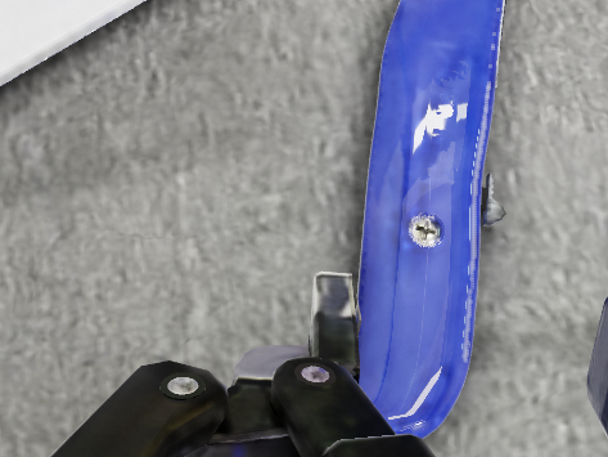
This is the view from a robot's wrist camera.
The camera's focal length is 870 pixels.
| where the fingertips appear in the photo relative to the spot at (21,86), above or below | below |
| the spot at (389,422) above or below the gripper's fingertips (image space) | below |
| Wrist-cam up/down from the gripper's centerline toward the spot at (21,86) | up |
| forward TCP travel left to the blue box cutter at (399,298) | 2.0 inches |
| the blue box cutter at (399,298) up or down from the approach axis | down |
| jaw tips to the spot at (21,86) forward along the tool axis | 3.6 inches |
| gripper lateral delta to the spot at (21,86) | 4.6 inches to the left |
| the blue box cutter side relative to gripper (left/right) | left |
